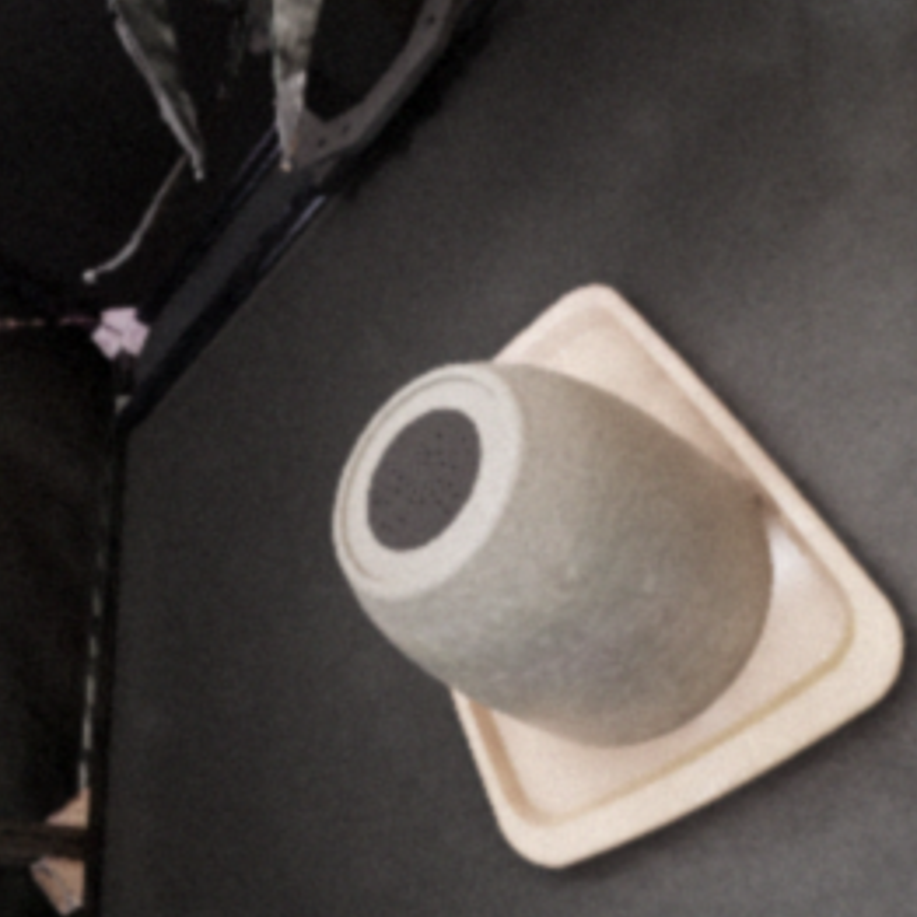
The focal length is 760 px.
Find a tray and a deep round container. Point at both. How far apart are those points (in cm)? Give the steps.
Tray: at (586, 810), depth ≈ 26.2 cm
Deep round container: at (509, 554), depth ≈ 20.3 cm
Difference across the image ≈ 10.0 cm
Depth difference = 26.2 - 20.3 = 5.9 cm
Total distance = √(difference across the image² + depth difference²) = √(10.0² + 5.9²) = 11.6 cm
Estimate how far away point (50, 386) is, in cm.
77.8
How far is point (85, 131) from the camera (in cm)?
75.5
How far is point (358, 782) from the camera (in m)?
0.360
